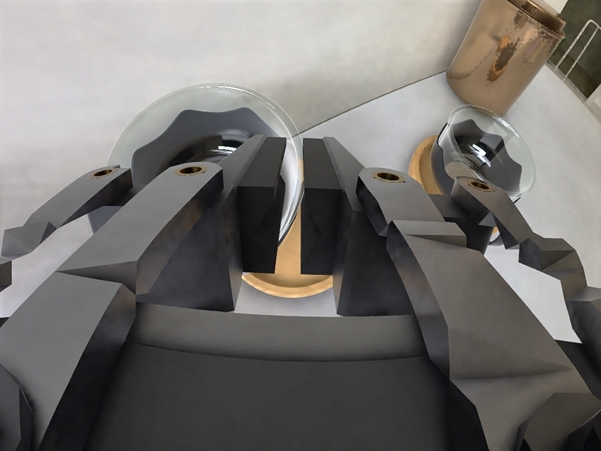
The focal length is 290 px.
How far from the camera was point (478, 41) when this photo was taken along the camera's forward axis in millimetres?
200

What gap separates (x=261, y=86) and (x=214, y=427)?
177 mm

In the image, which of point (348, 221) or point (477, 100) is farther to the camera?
point (477, 100)

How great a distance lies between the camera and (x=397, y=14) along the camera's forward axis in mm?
165

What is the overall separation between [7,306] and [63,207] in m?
0.231

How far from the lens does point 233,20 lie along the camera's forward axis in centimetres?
11.1

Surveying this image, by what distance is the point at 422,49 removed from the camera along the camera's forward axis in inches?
8.70

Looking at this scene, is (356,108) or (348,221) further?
(356,108)

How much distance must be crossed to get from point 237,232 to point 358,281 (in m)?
0.027

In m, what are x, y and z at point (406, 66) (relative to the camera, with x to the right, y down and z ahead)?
(0.102, -0.153, 0.232)

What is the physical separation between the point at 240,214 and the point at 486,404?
0.178 ft

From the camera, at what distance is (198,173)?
4.5 centimetres

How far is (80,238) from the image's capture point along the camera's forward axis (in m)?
0.155

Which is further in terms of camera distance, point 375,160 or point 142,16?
point 375,160

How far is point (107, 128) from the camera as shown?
115mm

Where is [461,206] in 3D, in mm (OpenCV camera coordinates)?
(30, -4, 47)

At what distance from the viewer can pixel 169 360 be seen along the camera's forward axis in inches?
0.76
